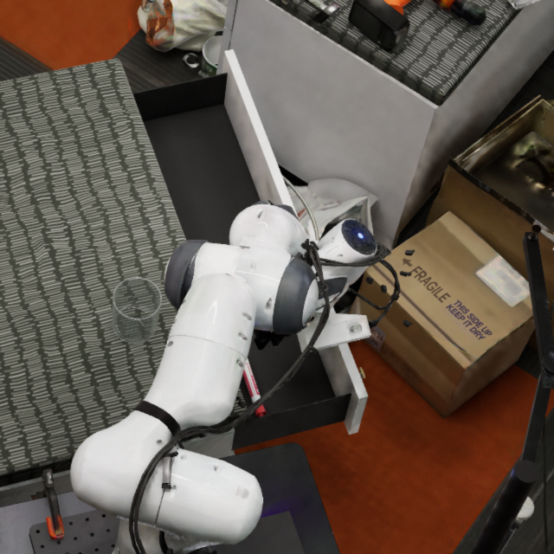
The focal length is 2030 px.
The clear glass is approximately 0.08 m in width.
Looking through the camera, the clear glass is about 3.41 m away.
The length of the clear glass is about 0.11 m.
